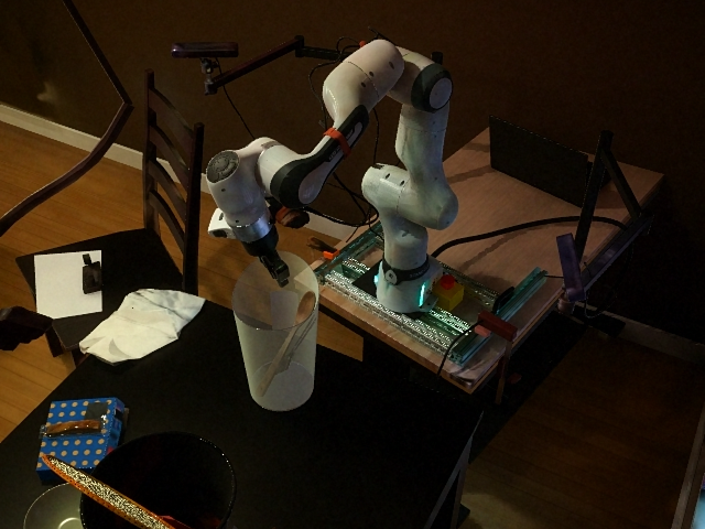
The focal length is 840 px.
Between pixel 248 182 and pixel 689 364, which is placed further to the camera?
pixel 689 364

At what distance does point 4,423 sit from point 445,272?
164.8 centimetres

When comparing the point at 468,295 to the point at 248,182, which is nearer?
the point at 248,182

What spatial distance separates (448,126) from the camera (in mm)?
3047

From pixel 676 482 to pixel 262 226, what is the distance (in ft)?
6.034

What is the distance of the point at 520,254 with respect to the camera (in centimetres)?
245.3

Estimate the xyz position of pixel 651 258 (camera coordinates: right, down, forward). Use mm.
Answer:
(1064, -22, 2978)

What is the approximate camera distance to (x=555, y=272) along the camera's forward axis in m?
2.394

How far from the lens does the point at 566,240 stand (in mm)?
1707

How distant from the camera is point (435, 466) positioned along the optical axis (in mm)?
1889

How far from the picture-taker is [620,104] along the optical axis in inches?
105.71

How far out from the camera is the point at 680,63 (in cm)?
251.8

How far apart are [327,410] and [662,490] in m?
1.348

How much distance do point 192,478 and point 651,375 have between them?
6.613 feet

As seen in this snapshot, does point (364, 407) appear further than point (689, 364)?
No

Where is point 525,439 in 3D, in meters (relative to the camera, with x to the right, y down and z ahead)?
(0.595, 0.599, 2.871)

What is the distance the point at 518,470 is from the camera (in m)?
2.777

